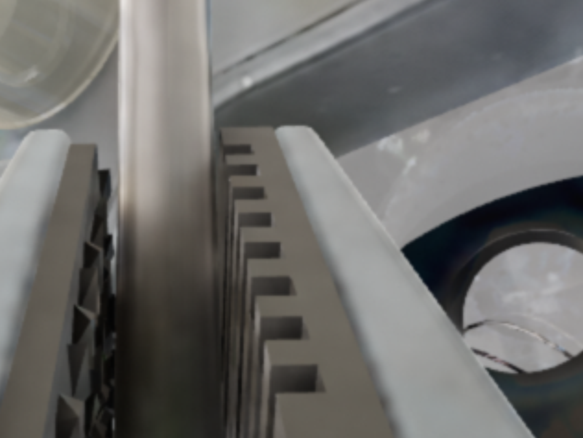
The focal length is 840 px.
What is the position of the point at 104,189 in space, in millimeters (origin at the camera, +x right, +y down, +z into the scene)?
(-14, -2, 61)

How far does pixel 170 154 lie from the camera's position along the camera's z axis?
5.9cm

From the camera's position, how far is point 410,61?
316mm

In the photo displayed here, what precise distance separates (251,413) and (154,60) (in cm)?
2.7

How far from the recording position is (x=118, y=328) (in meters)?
0.059

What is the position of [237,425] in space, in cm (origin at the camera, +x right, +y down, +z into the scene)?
(-0.3, 1.3, 5.1)

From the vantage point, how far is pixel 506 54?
0.329 m

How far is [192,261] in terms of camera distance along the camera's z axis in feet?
0.196

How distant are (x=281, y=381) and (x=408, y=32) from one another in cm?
27.2

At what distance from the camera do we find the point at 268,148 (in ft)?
0.198

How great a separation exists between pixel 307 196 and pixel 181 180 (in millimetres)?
11

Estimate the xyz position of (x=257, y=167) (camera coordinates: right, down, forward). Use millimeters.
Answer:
(-2, -3, 58)

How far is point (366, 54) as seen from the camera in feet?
0.994

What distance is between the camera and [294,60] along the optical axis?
300mm

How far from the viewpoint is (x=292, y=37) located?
0.988 ft
